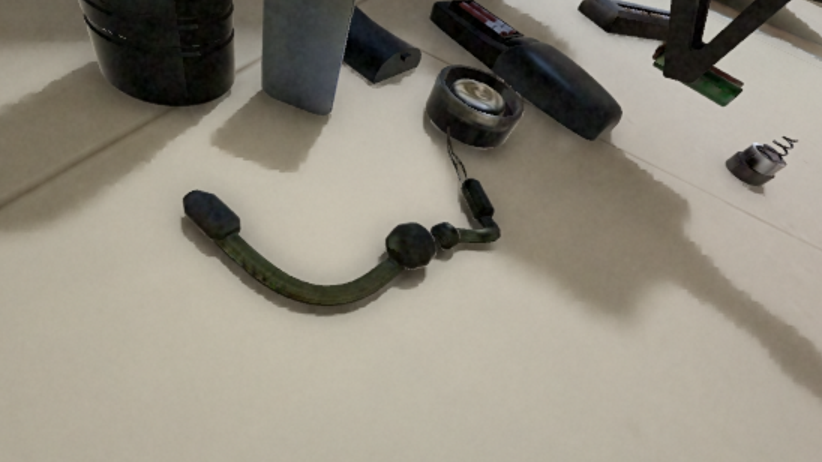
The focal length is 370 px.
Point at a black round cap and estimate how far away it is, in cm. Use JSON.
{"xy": [468, 110], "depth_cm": 17.9}
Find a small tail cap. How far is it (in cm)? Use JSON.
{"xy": [770, 162], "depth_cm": 24.7}
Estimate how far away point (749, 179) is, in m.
0.257
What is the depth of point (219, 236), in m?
0.117
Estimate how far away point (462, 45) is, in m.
0.270
